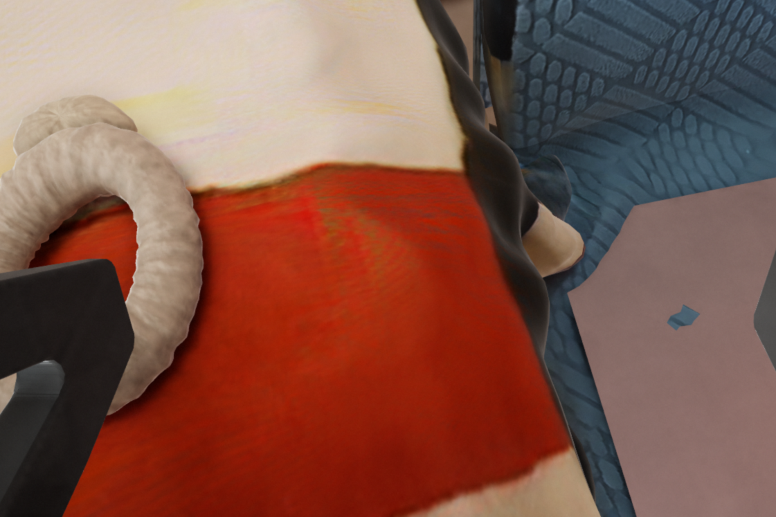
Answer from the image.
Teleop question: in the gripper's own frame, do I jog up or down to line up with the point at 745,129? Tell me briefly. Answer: Move down.
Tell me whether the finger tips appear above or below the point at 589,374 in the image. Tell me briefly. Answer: In the image, the finger tips are above the point at 589,374.
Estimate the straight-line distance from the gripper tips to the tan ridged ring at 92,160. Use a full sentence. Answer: From the fingertips, the distance to the tan ridged ring comes to 9.9 centimeters.
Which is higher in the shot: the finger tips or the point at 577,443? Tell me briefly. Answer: The finger tips are higher in the shot.
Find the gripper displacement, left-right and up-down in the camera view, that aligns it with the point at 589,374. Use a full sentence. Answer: To point right at the point at 589,374, I need to shift 8.6 centimeters right and 14.8 centimeters down.
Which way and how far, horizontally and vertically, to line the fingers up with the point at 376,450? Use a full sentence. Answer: Aligning the claw with the point at 376,450 in the gripper frame takes 1.3 centimeters left and 6.2 centimeters down.
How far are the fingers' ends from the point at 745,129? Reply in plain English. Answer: Straight-line range from the fingertips to the point at 745,129: 32.8 centimeters.
